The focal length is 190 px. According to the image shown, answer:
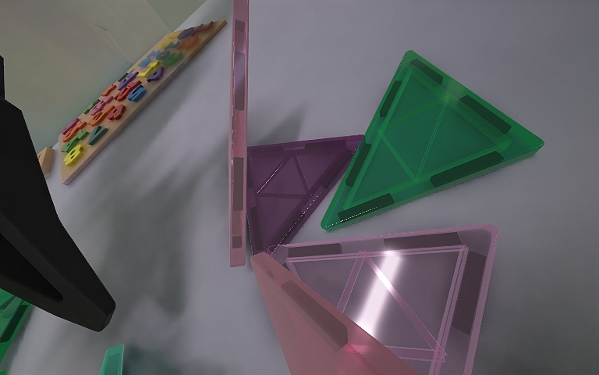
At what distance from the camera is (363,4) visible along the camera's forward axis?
14.4 centimetres

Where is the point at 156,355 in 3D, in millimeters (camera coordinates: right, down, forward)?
(-58, 69, 76)

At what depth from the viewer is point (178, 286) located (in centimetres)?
8.8

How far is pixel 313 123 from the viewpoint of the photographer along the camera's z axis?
4.08 inches

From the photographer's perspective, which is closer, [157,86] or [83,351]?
[83,351]

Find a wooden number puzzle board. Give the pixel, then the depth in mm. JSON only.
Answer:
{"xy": [83, 133], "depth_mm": 259}

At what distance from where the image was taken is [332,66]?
0.121 meters

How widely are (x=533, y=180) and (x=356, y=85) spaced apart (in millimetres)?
82

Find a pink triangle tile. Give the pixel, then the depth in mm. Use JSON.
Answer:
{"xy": [235, 192], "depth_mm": 67}

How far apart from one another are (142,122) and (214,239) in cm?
21.3

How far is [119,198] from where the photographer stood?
151mm

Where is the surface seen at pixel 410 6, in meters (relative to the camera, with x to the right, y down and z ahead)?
(0.070, -0.114, 0.119)

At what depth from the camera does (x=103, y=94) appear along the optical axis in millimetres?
341

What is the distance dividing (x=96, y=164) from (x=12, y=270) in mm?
204

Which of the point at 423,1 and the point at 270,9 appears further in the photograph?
the point at 270,9

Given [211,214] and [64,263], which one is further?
[211,214]

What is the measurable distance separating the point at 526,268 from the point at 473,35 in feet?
0.342

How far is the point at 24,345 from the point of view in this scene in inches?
4.42

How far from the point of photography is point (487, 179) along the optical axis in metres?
0.060
